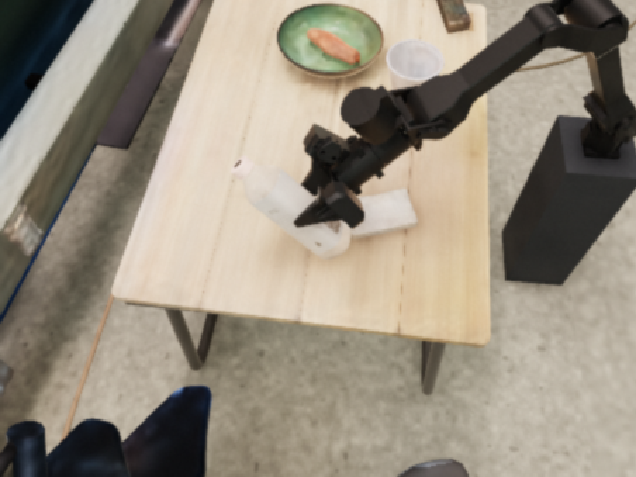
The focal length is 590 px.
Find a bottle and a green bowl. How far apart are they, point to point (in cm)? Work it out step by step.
Bottle: at (276, 204), depth ≈ 84.0 cm
Green bowl: at (345, 26), depth ≈ 123.6 cm
Offset across the image ≈ 38.6 cm
Depth offset = 123.6 - 84.0 = 39.6 cm
Total distance = sqrt(offset across the image^2 + depth offset^2) = sqrt(38.6^2 + 39.6^2) = 55.3 cm
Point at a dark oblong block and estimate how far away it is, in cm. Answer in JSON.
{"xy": [452, 20], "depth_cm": 124.9}
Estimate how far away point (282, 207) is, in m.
0.843
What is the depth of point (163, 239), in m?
0.963
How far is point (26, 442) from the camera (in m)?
0.673
